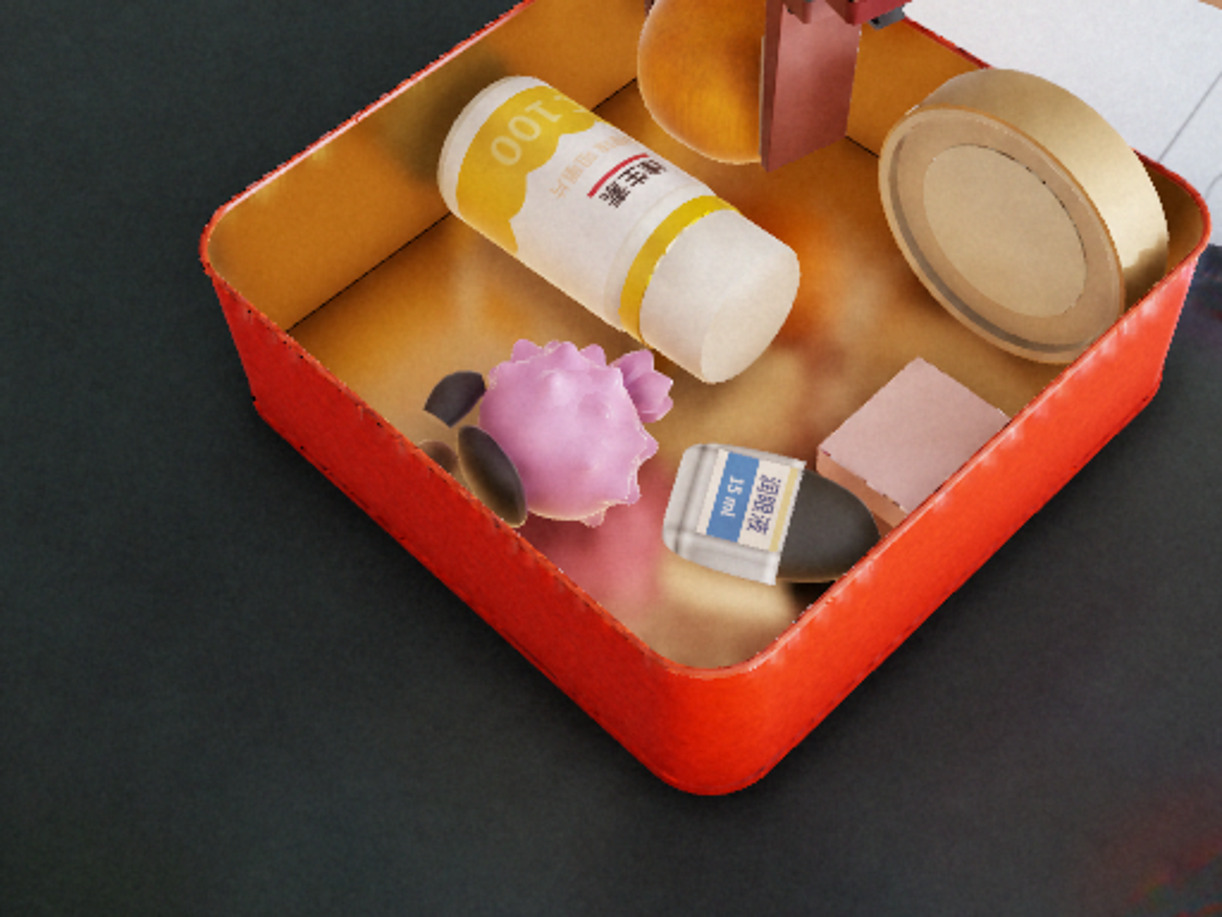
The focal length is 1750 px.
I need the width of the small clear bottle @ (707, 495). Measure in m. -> Looks like 0.028 m.
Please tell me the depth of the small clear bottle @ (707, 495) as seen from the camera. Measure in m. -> The depth is 0.404 m.
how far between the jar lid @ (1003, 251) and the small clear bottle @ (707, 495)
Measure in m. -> It comes to 0.094 m.
